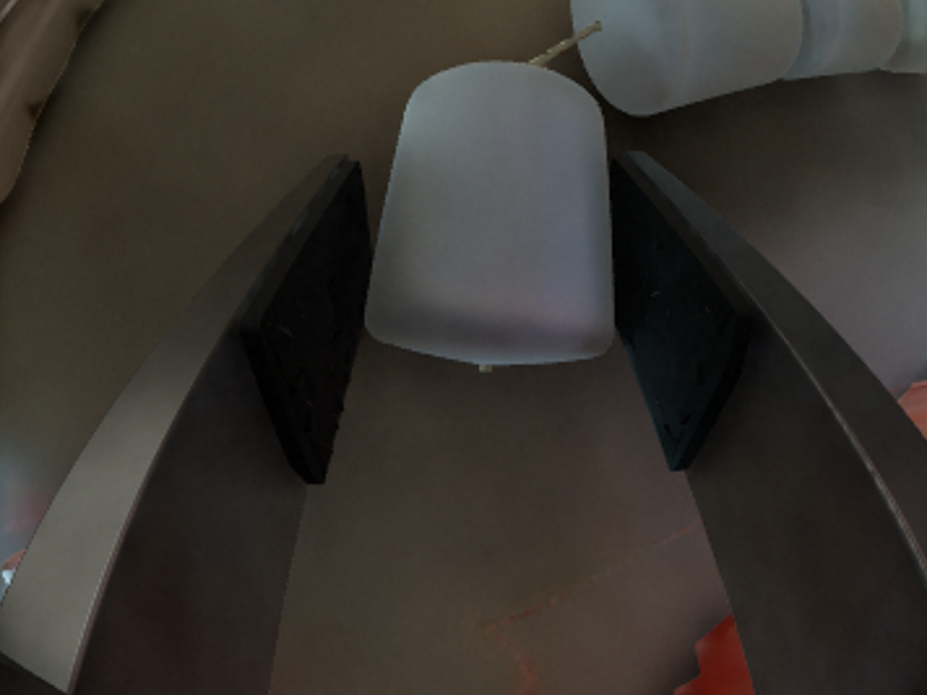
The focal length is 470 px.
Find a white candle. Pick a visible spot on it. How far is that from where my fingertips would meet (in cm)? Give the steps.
Where the fingertips would meet: at (486, 221), depth ≈ 7.9 cm
White candle: at (470, 199), depth ≈ 5.7 cm
Forward = object depth - fingertip depth = 5.7 - 7.9 = -2.2 cm
Right of the fingertips ≈ -0.2 cm
Down from the fingertips ≈ 0.0 cm
Distance = √(forward² + right² + down²) = √((-2.2)² + (-0.2)² + 0.0²) = 2.2 cm
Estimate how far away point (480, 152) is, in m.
0.06
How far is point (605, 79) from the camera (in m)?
0.09
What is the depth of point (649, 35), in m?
0.07
